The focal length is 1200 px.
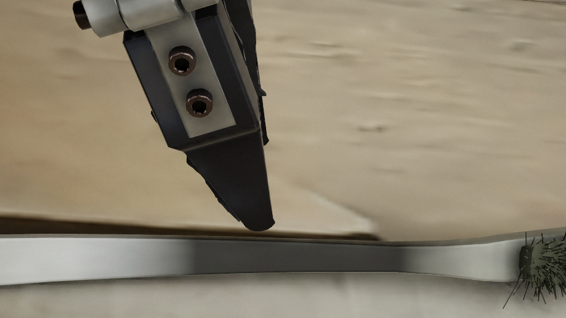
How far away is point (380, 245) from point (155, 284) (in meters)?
0.06

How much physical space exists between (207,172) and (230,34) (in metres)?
0.03

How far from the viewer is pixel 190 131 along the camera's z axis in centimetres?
24.1

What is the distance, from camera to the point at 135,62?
23.2 centimetres

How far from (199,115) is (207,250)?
65mm

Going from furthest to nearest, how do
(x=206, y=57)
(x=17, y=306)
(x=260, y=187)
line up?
1. (x=17, y=306)
2. (x=260, y=187)
3. (x=206, y=57)

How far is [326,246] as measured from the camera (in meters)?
0.30

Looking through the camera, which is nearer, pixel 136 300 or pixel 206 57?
pixel 206 57

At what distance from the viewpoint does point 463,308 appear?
0.987 ft

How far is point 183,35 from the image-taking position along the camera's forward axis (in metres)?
0.23

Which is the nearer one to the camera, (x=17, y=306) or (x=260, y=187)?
(x=260, y=187)

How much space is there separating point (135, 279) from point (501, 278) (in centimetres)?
9.1

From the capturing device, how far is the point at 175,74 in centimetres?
23.0

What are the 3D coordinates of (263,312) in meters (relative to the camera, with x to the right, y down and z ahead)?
(-0.005, 0.037, 0.290)

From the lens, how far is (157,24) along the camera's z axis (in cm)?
21.7

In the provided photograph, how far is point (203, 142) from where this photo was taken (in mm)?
246

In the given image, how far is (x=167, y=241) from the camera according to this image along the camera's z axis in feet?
0.95

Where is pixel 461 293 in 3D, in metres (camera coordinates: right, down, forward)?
(0.046, 0.034, 0.306)

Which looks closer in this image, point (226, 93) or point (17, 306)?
point (226, 93)

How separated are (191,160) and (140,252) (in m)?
0.04

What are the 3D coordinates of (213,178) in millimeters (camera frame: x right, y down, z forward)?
(-15, 4, 257)

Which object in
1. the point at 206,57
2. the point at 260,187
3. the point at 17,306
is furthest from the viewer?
the point at 17,306

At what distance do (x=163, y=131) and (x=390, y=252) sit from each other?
0.08 metres
